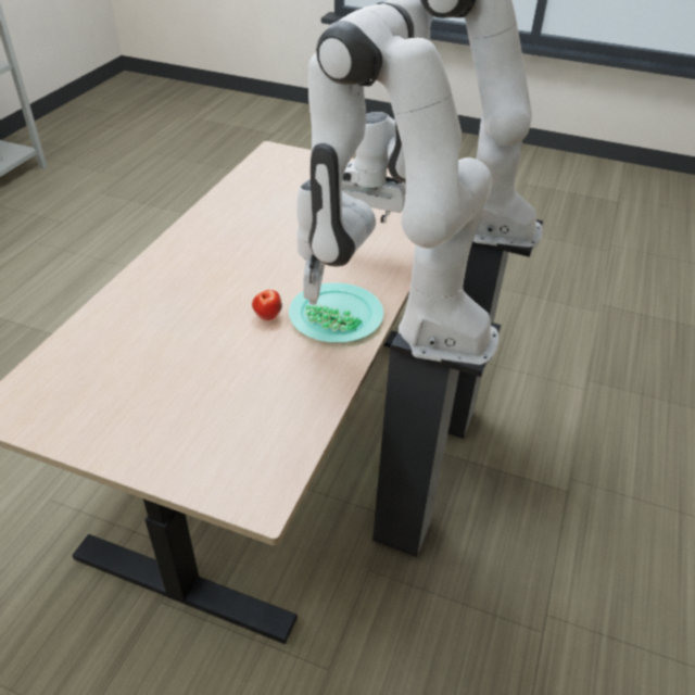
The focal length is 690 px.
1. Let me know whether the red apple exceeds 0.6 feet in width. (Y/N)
N.
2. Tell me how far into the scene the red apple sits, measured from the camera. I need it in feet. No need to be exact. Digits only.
6
